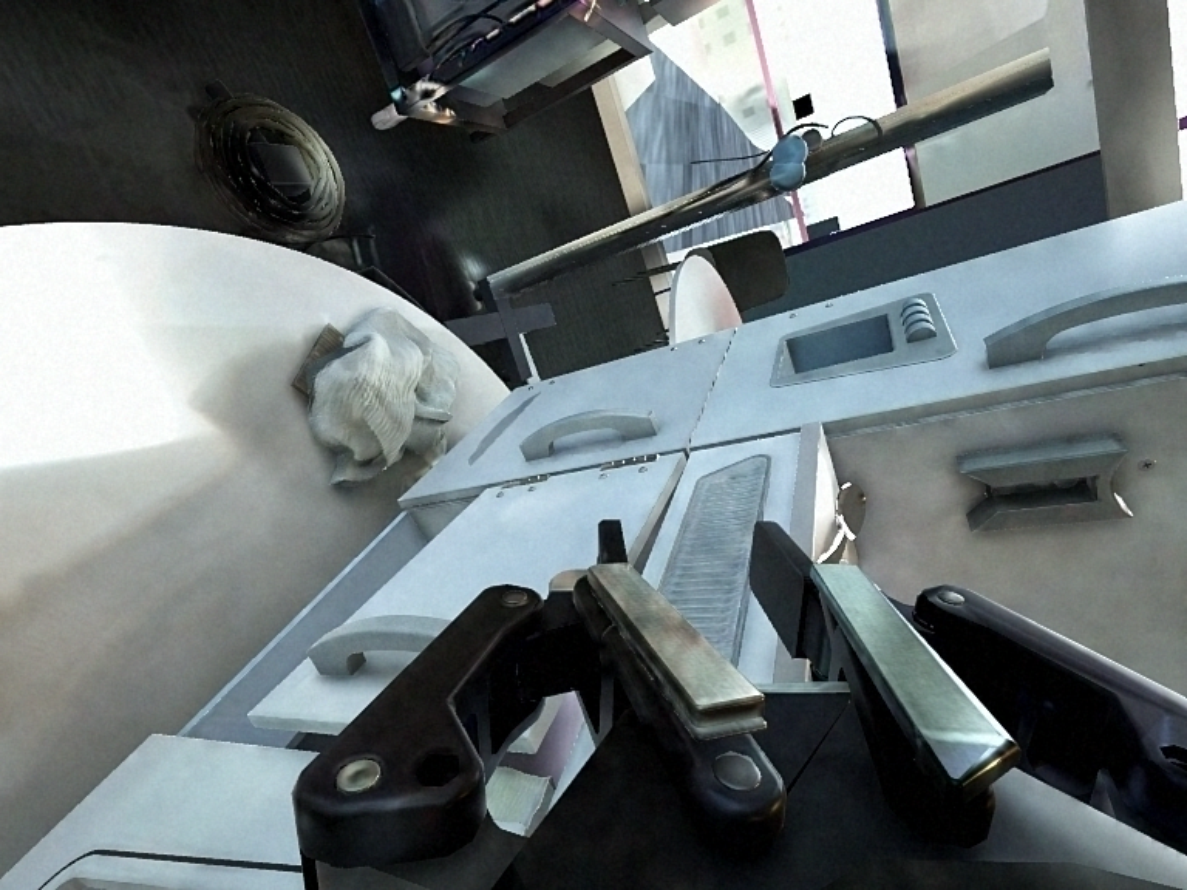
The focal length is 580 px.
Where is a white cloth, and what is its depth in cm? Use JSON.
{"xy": [362, 421], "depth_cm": 55.6}
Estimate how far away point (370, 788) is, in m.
0.073
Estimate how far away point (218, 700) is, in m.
0.380
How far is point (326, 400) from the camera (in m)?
0.545
